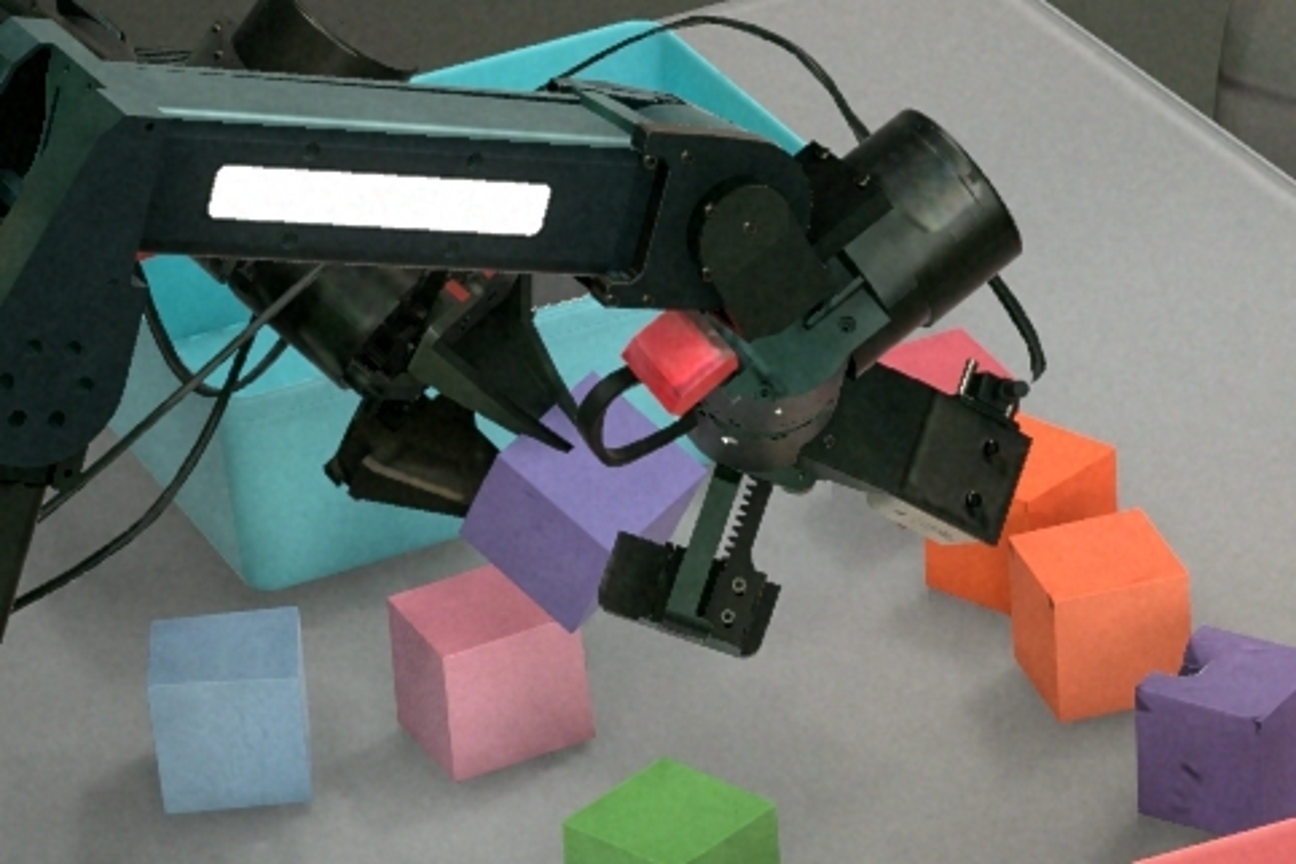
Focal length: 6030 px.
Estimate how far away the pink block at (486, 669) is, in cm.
255.4
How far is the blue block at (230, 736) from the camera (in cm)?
251.8
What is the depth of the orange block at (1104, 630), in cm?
256.2
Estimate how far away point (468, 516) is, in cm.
231.0
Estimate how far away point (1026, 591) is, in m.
2.503
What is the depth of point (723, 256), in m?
1.971
